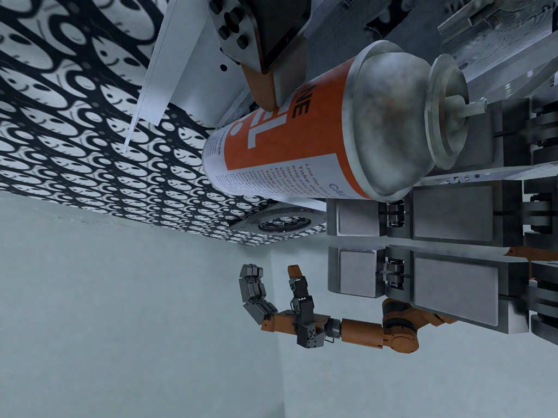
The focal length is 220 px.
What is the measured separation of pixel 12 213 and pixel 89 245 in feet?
0.414

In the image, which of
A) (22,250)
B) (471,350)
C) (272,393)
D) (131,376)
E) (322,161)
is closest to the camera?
(322,161)

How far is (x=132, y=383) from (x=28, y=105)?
545mm

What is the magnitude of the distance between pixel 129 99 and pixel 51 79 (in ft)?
0.179

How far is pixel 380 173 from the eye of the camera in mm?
85

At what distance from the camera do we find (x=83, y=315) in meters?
0.433

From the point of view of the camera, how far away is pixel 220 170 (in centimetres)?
17.4

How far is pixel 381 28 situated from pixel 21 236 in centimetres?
60.7

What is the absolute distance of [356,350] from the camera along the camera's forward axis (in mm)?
781

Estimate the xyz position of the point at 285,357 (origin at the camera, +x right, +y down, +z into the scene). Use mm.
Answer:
(26, 606, 904)

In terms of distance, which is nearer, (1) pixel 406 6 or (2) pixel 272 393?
(1) pixel 406 6

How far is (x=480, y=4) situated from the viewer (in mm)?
110

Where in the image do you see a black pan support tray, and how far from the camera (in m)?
(250, 223), 0.501 m

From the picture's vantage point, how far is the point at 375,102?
7.6cm

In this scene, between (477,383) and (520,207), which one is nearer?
(520,207)

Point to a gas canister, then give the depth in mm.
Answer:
(399, 126), 75 mm

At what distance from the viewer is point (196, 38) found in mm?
100

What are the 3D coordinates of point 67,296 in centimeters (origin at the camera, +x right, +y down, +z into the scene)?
(-40.2, 16.6, 42.1)

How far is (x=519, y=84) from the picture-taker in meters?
0.220
